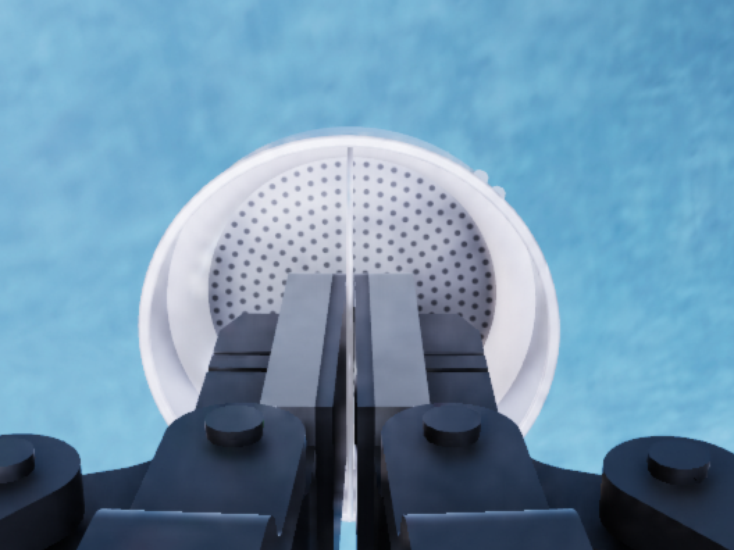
depth to pixel (541, 322) = 0.169 m.
spatial distance pixel (24, 482) to pixel (485, 320) = 0.084 m.
distance camera to pixel (324, 413) = 0.122 m.
nearer the camera, pixel (24, 482) or pixel (494, 210) = Pixel (24, 482).
camera depth of pixel (243, 427) = 0.113 m.
